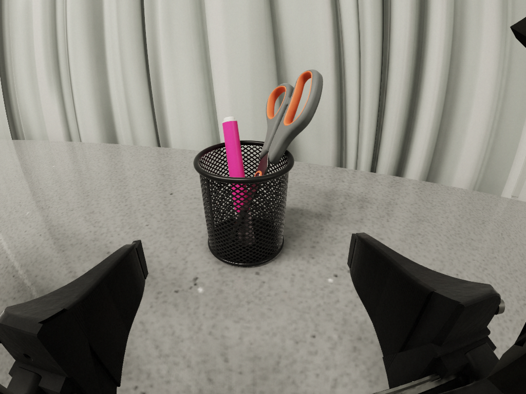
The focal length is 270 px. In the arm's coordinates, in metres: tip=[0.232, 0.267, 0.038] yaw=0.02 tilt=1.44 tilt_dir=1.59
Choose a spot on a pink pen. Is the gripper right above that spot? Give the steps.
Pink pen: at (229, 128)
Going straight down, the gripper lands at: (251, 359)
Error right in the picture ≈ -0.013 m
Error up in the picture ≈ 0.172 m
Picture right, in the arm's axes = (cos(yaw), sin(yaw)) = (cos(0.02), sin(0.02)) = (1.000, 0.020)
Picture up, in the arm's axes = (-sin(yaw), cos(yaw)) = (-0.020, 1.000)
Move = error right · picture right + error up · picture up = -0.013 · (1.000, 0.020) + 0.172 · (-0.020, 1.000) = (-0.016, 0.172) m
Target = tip + move = (0.232, 0.267) + (-0.016, 0.172) = (0.216, 0.439) m
Distance to move = √((-0.016)² + 0.172²) = 0.173 m
Lined up (within 0.02 m)? 0.173 ≥ 0.02, so no
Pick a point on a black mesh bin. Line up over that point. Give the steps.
Black mesh bin: at (263, 250)
Going straight down, the gripper lands at: (251, 359)
Error right in the picture ≈ 0.017 m
Error up in the picture ≈ 0.104 m
Picture right, in the arm's axes = (cos(yaw), sin(yaw)) = (cos(0.02), sin(0.02)) = (1.000, 0.020)
Picture up, in the arm's axes = (-sin(yaw), cos(yaw)) = (-0.020, 1.000)
Move = error right · picture right + error up · picture up = 0.017 · (1.000, 0.020) + 0.104 · (-0.020, 1.000) = (0.015, 0.104) m
Target = tip + move = (0.232, 0.267) + (0.015, 0.104) = (0.247, 0.371) m
Distance to move = √(0.015² + 0.104²) = 0.105 m
Already lined up (within 0.02 m)? 0.105 ≥ 0.02, so no
